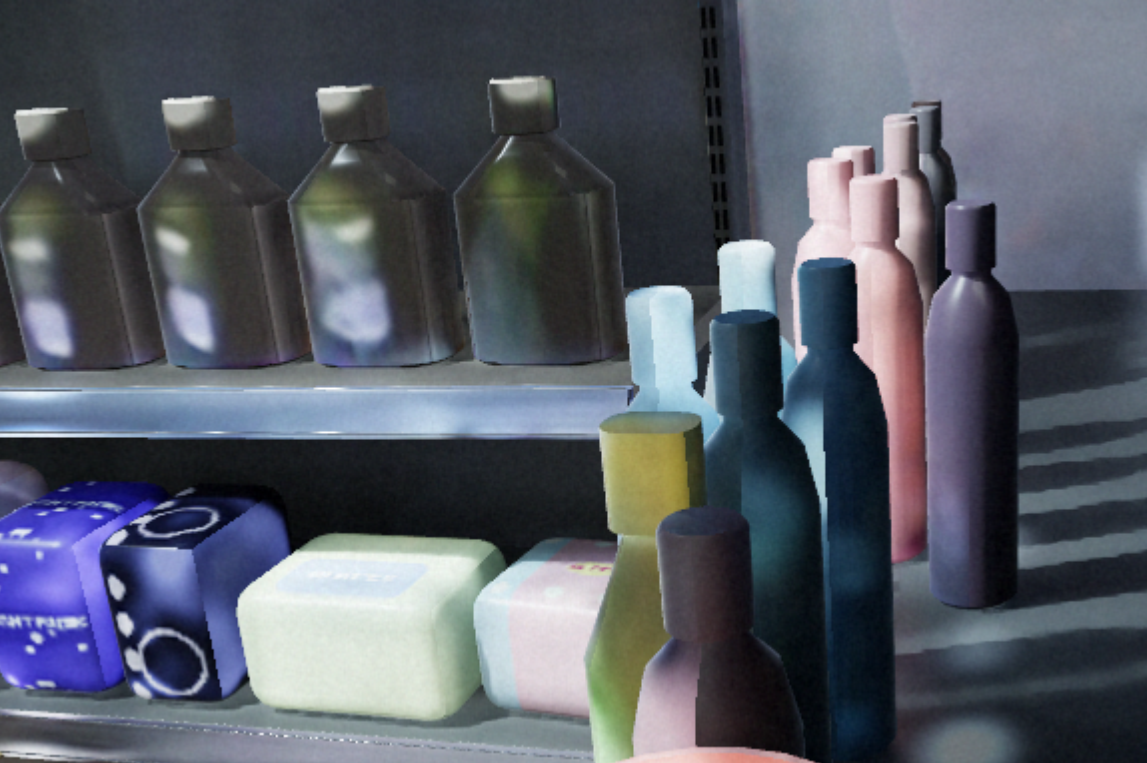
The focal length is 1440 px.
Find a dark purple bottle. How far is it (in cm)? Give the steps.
Pixel: (970, 390)
Edge pixels: (972, 199), (972, 610)
Size in the image = 610 - 199 = 411 px
Real size ≈ 19.1 cm
Depth = focal length × real size / size in the image = 1440 × 19.1 / 411 = 66.9 cm
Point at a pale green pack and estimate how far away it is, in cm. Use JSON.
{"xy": [404, 624], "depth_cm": 109.1}
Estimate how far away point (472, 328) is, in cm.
110.6
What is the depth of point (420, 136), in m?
1.344
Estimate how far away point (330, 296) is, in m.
1.109
